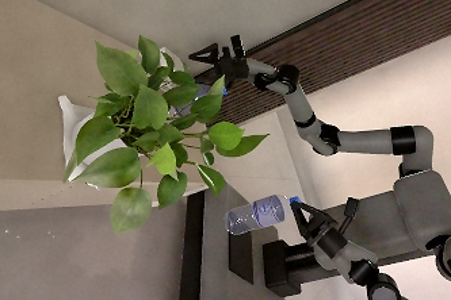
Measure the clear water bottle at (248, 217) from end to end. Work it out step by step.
Real size ≈ 17.1 cm
Endpoints: (225, 226), (289, 204)
Size in the image = √((289 − 225)² + (226 − 204)²) = 68 px
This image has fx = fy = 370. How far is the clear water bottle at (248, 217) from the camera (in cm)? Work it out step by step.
Depth = focal length × real size / size in the image = 370 × 17.1 / 68 = 93.0 cm
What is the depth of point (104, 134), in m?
0.461
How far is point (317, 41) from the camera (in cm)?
108.4
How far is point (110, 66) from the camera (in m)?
0.464
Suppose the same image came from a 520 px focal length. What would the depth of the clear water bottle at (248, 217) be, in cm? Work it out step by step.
Depth = focal length × real size / size in the image = 520 × 17.1 / 68 = 130.8 cm
